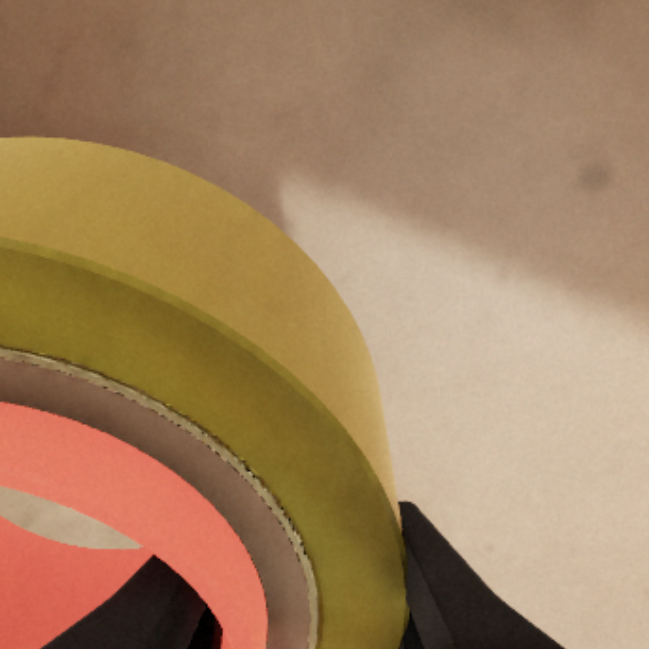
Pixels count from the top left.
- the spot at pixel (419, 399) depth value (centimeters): 21
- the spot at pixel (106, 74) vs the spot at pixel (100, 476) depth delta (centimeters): 9
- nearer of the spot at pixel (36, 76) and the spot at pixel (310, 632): spot at pixel (310, 632)
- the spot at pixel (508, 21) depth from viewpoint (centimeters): 16
